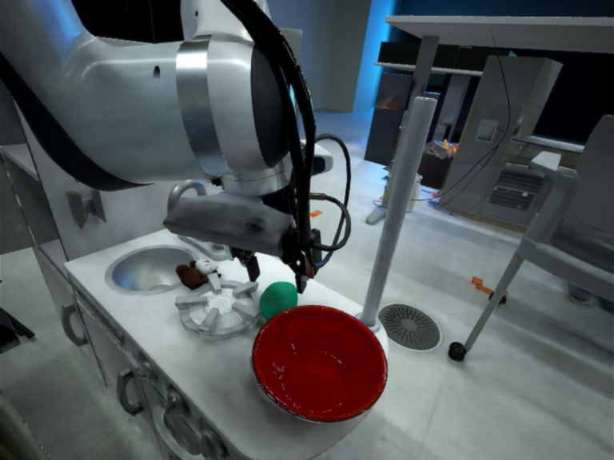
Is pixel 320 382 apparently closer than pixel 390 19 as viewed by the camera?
Yes

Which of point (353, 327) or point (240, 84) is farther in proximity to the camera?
point (353, 327)

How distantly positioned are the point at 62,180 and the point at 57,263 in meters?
0.27

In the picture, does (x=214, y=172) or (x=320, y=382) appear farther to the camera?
(x=320, y=382)

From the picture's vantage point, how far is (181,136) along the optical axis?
19.1 cm

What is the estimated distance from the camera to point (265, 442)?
0.33 m

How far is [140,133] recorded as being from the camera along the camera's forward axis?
190 millimetres

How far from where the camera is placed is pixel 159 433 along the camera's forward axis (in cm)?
43.2

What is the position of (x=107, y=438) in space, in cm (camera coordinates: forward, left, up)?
(69.4, 46.4, -48.6)

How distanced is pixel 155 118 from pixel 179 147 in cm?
2.1

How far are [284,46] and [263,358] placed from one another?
32.5 cm

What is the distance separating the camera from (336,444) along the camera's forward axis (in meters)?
0.34

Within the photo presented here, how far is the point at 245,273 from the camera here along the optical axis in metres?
0.59

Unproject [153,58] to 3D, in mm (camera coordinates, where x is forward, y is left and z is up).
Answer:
(186, 96, 107)

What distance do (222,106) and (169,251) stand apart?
53.9 cm

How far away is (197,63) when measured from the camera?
0.18m

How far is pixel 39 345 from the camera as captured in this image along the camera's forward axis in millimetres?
883
